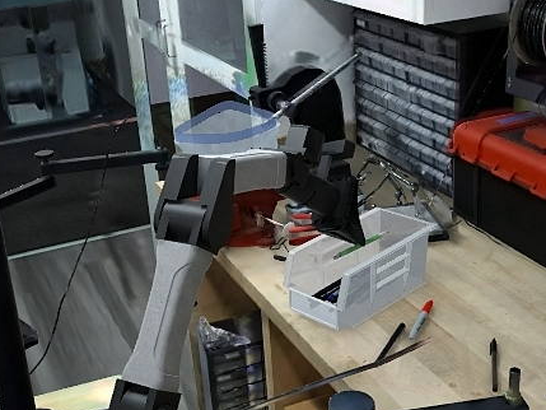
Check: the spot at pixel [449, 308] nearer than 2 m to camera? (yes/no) yes
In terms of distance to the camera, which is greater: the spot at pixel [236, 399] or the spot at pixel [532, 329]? the spot at pixel [236, 399]
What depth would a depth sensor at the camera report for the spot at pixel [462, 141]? 1.85 m
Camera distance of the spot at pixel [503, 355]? 1.40 m
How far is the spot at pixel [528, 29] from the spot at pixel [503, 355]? 0.68 m
